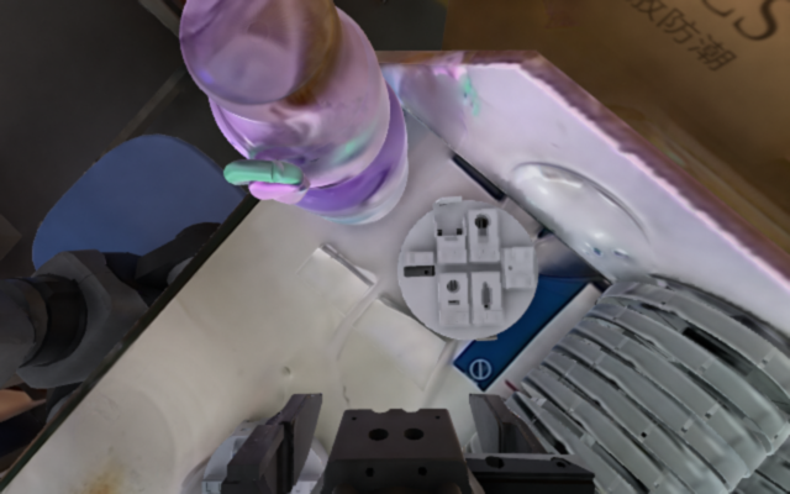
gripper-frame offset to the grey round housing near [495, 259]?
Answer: 7.3 cm to the right; 7.8 cm up; 4.6 cm forward
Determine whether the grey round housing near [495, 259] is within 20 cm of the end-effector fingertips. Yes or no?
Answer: yes
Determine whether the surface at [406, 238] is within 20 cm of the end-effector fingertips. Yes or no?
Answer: yes
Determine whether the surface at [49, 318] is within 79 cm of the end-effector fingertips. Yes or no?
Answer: yes
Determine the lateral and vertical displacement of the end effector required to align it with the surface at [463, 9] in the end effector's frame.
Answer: 5.6 cm to the right; 28.4 cm up
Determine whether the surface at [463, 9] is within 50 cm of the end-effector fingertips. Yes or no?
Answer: yes
